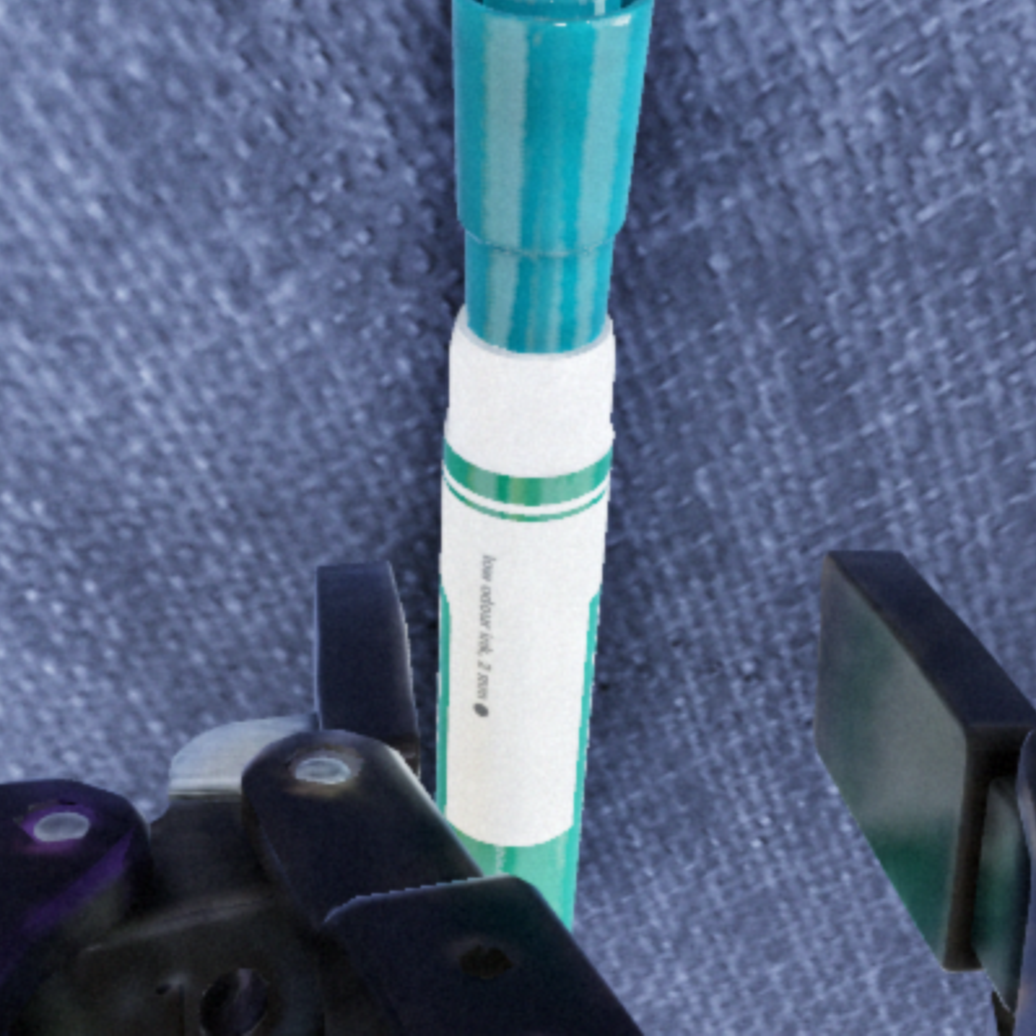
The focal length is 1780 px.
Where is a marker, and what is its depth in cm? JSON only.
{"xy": [530, 505], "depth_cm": 17.8}
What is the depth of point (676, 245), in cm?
18.2
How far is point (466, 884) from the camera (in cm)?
10.4
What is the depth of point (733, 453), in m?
0.197
